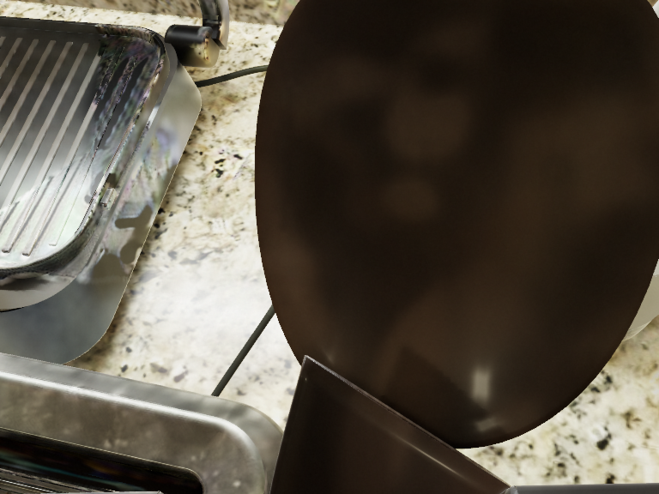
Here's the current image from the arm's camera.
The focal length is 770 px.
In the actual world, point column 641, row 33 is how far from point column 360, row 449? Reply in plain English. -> The distance separating point column 641, row 33 and point column 360, row 449 is roughly 8 cm.
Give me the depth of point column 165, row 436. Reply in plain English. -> From the look of it, point column 165, row 436 is 29 cm from the camera.
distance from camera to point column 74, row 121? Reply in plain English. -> Along the camera's viewing axis, point column 74, row 121 is 55 cm out.
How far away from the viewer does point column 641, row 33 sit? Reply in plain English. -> From the lens, point column 641, row 33 is about 12 cm away.
